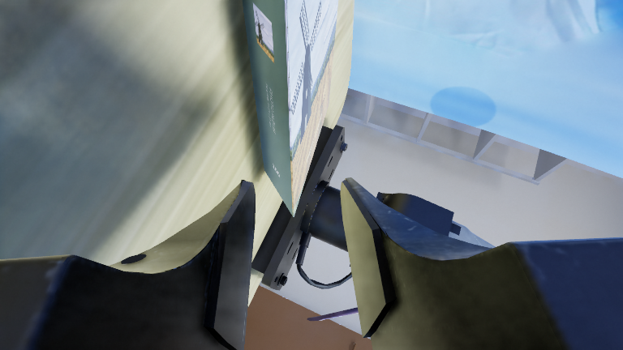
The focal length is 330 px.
Is the landscape photo album located at x=285, y=126 less than 30 millimeters from where the fingers end? Answer in JSON.
=> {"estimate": false}
Am I to the right of point x=611, y=67, meaning I should slide left? Answer in JSON.
=> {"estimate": false}
Is point x=407, y=211 found on the right side of the jaws from the camera's view? Answer in JSON.
=> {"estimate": true}
Is point x=277, y=83 at a distance of less than 80 millimeters from the tips of the gripper fingers? Answer in JSON.
=> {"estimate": true}
